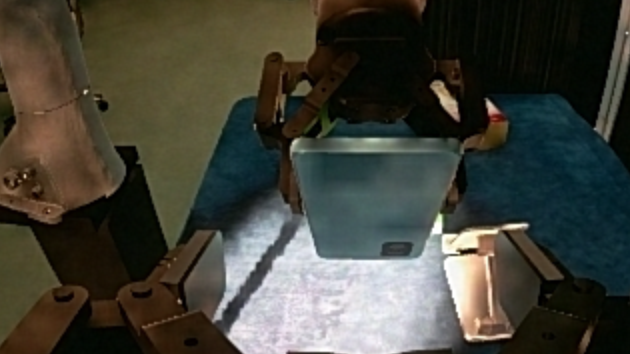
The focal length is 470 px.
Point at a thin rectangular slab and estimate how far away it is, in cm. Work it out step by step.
Pixel: (373, 221)
Opposite edges: (302, 199), (446, 199)
Span in the image = 446 - 302 = 144 px
Real span: about 7.5 cm
Depth = focal length * real span / span in the image = 470 * 7.5 / 144 = 24.5 cm
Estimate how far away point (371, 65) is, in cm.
29.3
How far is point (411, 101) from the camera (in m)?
0.28
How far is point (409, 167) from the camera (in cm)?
20.8
